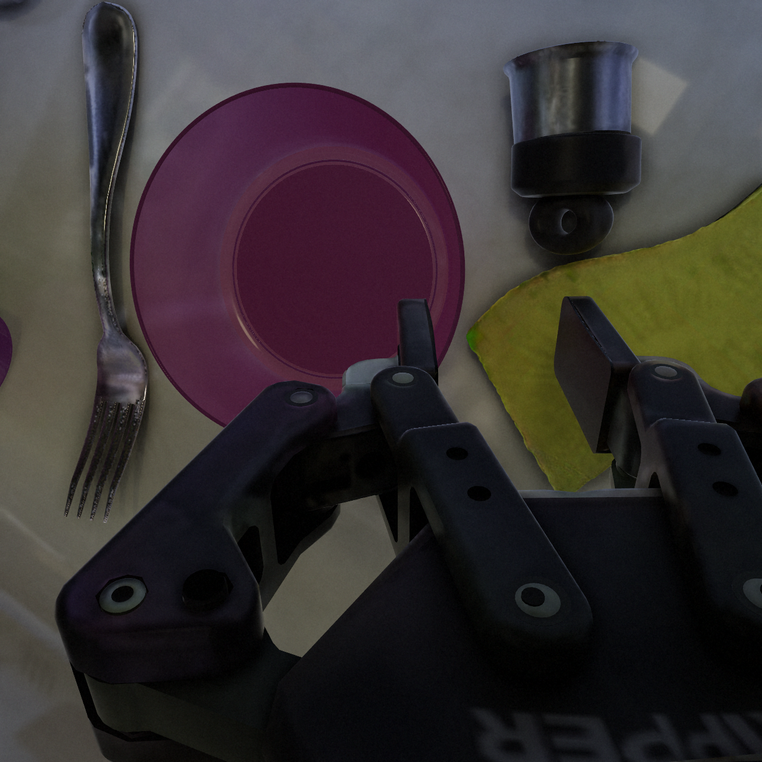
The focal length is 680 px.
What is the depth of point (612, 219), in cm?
22.4
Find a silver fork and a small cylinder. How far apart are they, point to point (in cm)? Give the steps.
Silver fork: pixel (117, 85), depth ≈ 27.8 cm
Small cylinder: pixel (592, 134), depth ≈ 20.7 cm
Difference across the image ≈ 17.9 cm
Depth difference = 27.8 - 20.7 = 7.1 cm
Straight-line distance = √(difference across the image² + depth difference²) = √(17.9² + 7.1²) = 19.3 cm
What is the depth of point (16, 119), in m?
0.299
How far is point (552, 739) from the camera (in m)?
0.066
